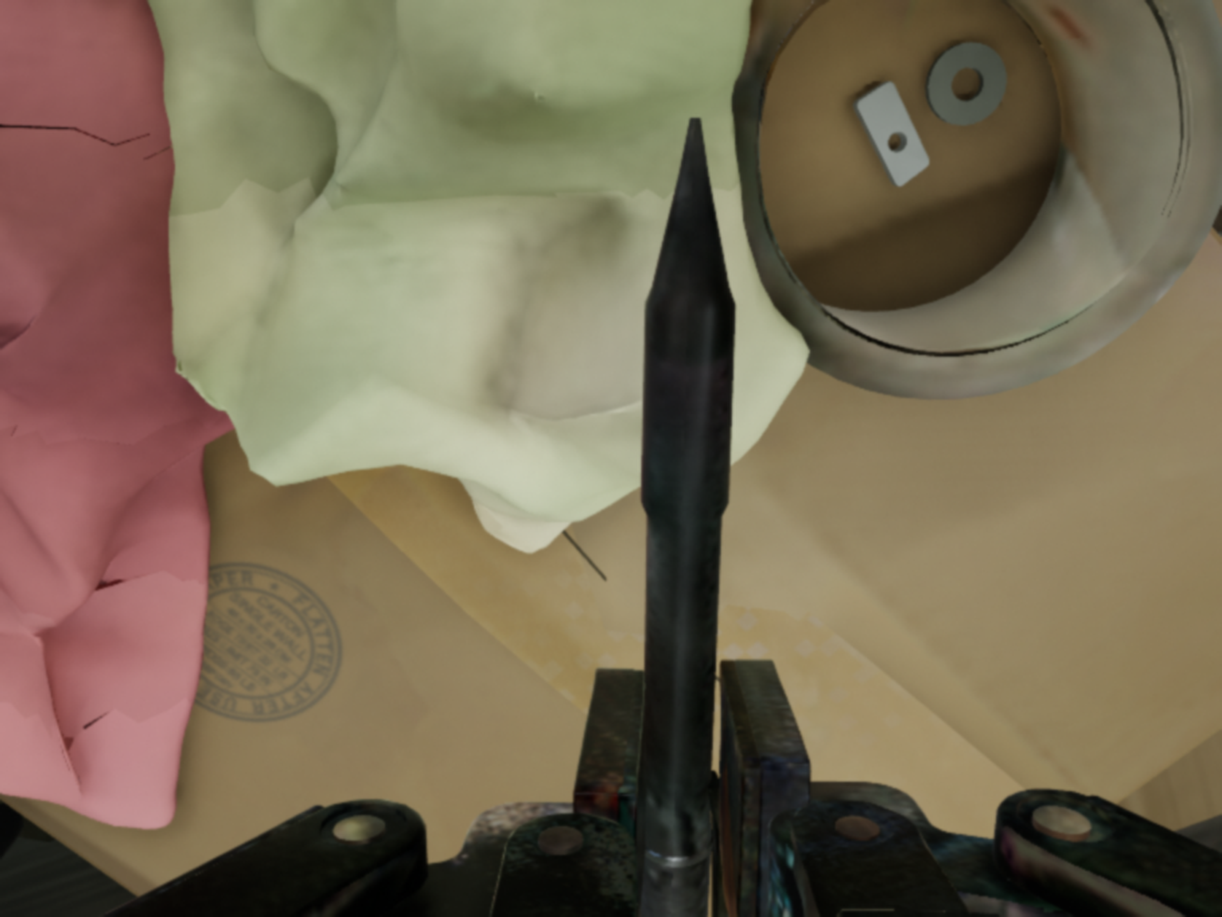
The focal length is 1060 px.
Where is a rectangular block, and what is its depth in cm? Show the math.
Position in the image: (879, 121)
Edges: (870, 89), (914, 176)
Span in the image = sqrt((914 - 870)^2 + (176 - 89)^2) = 97 px
Real span ≈ 2.3 cm
Depth = focal length * real span / span in the image = 1060 * 2.3 / 97 = 25.1 cm
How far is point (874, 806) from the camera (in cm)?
10.5
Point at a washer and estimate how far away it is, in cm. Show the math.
Position in the image: (958, 115)
Edges: (965, 43), (965, 125)
Span in the image = 125 - 43 = 82 px
Real span ≈ 1.8 cm
Depth = focal length * real span / span in the image = 1060 * 1.8 / 82 = 23.3 cm
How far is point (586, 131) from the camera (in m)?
0.17
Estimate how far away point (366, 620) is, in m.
0.28
